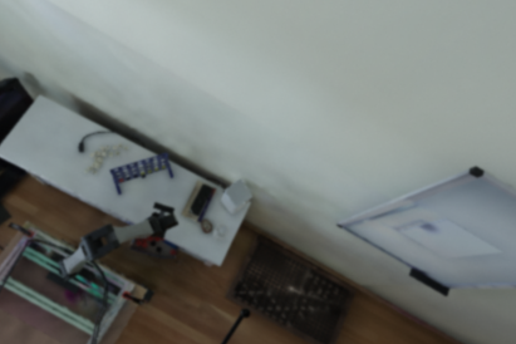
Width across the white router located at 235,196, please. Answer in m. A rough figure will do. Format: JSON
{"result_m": 0.1}
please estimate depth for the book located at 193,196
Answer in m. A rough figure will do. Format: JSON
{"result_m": 2.0}
